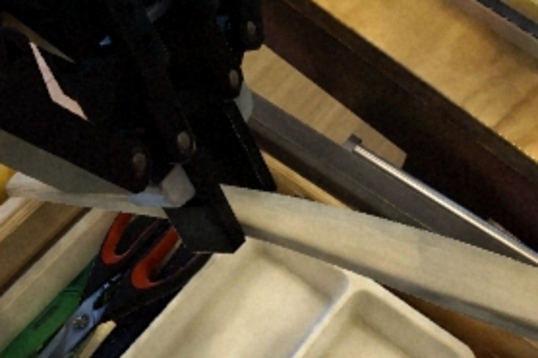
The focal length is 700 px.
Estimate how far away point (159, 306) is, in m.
0.508
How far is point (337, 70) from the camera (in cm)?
54.1
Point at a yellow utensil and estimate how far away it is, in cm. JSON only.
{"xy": [535, 304], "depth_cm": 17.9}
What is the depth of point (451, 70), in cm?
46.6
